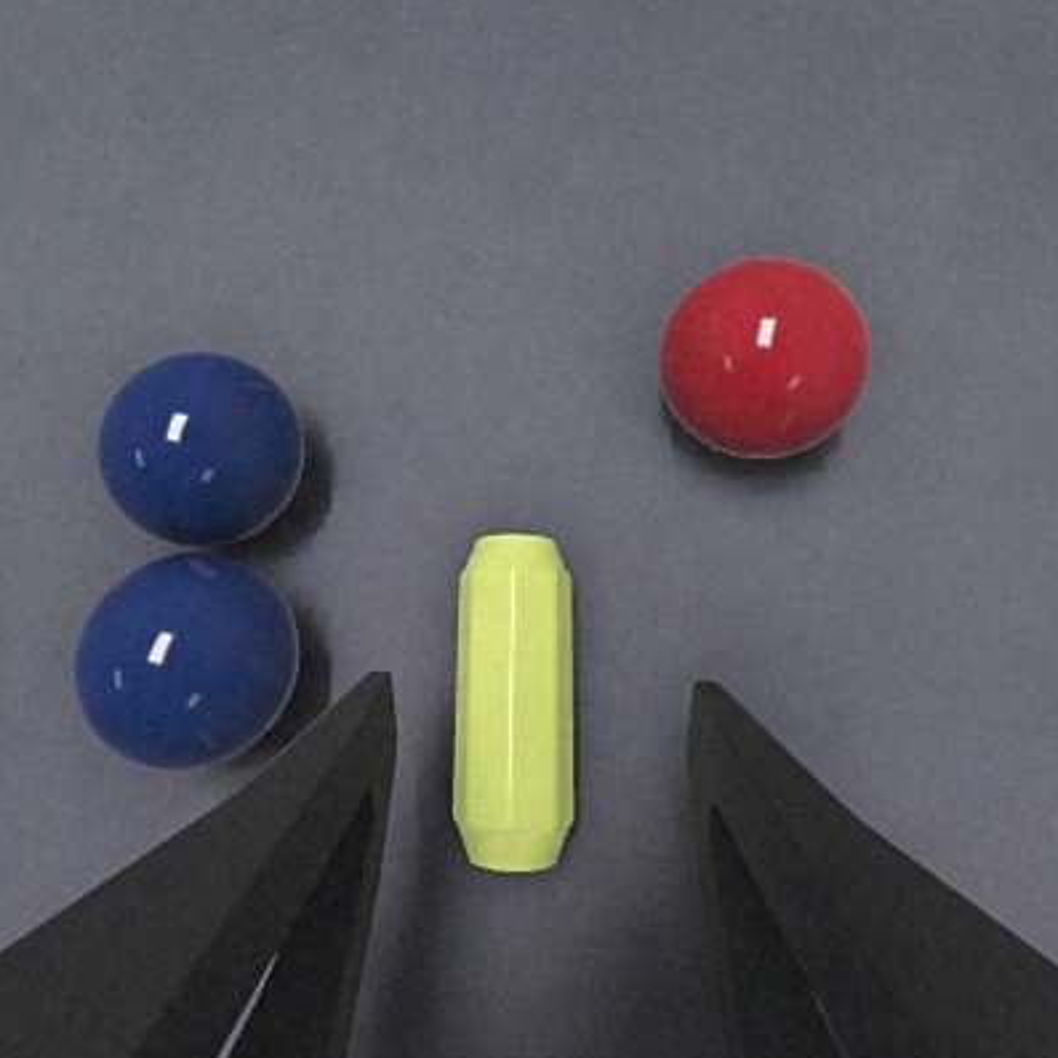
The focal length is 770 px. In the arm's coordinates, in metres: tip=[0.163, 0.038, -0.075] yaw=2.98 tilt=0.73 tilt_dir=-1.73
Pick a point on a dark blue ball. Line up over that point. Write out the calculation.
Dark blue ball: at (209, 659)
Where the gripper would land: (540, 706)
Gap right in the picture: about -0.048 m
Gap up in the picture: about 0.005 m
Picture right, in the arm's axes = (cos(yaw), sin(yaw)) = (cos(2.98), sin(2.98)) = (-0.987, 0.161)
Picture up, in the arm's axes = (-sin(yaw), cos(yaw)) = (-0.161, -0.987)
Move = gap right * picture right + gap up * picture up = -0.048 * (-0.987, 0.161) + 0.005 * (-0.161, -0.987) = (0.047, -0.013) m
Target = tip + move = (0.163, 0.038) + (0.047, -0.013) = (0.210, 0.025) m
Length of the move = sqrt(0.047^2 + (-0.013)^2) = 0.049 m
Lined up already (within 0.02 m)? 0.049 >= 0.02, so no
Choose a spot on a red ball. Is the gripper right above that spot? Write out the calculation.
Red ball: at (776, 334)
Where the gripper would land: (540, 706)
Gap right in the picture: about 0.036 m
Gap up in the picture: about 0.055 m
Picture right, in the arm's axes = (cos(yaw), sin(yaw)) = (cos(2.98), sin(2.98)) = (-0.987, 0.161)
Picture up, in the arm's axes = (-sin(yaw), cos(yaw)) = (-0.161, -0.987)
Move = gap right * picture right + gap up * picture up = 0.036 * (-0.987, 0.161) + 0.055 * (-0.161, -0.987) = (-0.044, -0.048) m
Target = tip + move = (0.163, 0.038) + (-0.044, -0.048) = (0.119, -0.010) m
Length of the move = sqrt((-0.044)^2 + (-0.048)^2) = 0.065 m
Lined up (within 0.02 m)? 0.065 >= 0.02, so no
